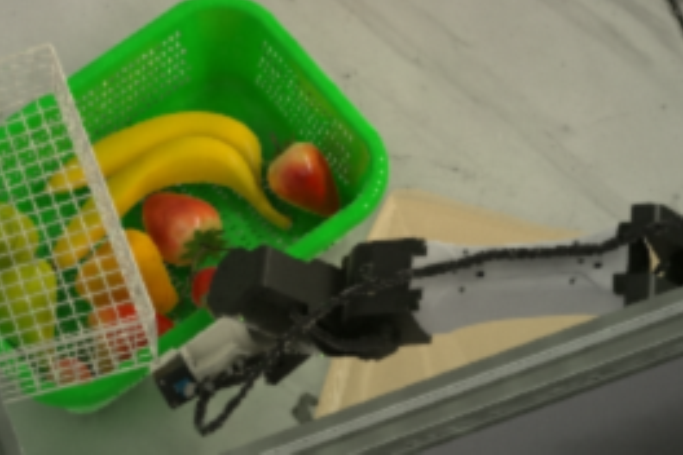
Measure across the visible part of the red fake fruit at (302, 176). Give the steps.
Actual size: about 5.3 cm
Edge pixels: (290, 202), (317, 147)
Apparent size = sqrt((317 - 290)^2 + (202 - 147)^2) = 61 px
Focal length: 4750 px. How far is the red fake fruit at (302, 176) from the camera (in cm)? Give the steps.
Depth = focal length * actual size / apparent size = 4750 * 5.3 / 61 = 412.7 cm
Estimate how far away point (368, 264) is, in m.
3.751
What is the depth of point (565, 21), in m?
4.194
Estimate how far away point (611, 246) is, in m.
3.662
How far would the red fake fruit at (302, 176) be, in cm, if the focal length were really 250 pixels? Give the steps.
Depth = focal length * actual size / apparent size = 250 * 5.3 / 61 = 21.7 cm
